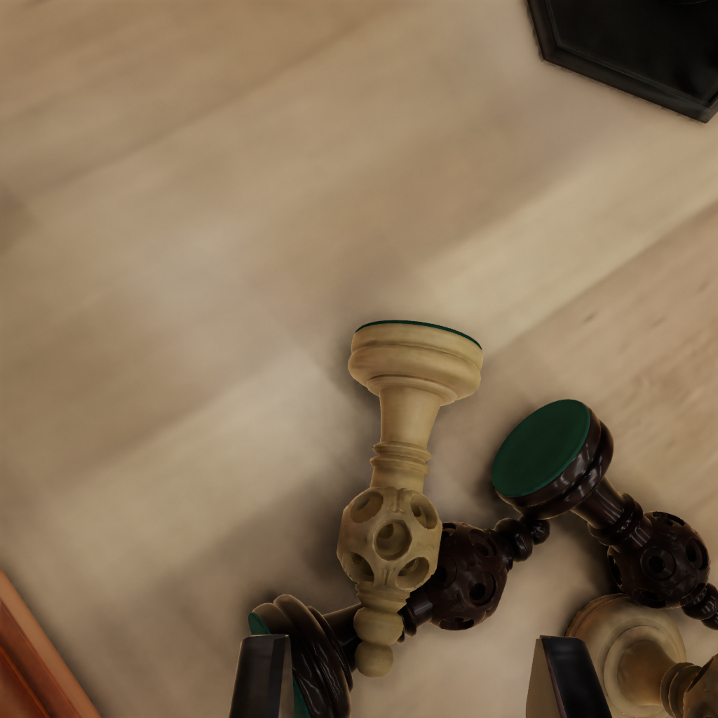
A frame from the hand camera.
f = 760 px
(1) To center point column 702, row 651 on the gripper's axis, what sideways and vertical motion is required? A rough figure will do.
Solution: Right 8 cm, down 6 cm.
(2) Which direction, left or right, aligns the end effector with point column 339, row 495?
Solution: Left.
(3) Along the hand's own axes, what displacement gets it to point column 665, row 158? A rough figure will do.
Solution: Right 7 cm, up 5 cm, forward 12 cm.
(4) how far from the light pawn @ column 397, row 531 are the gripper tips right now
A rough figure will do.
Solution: 3 cm.
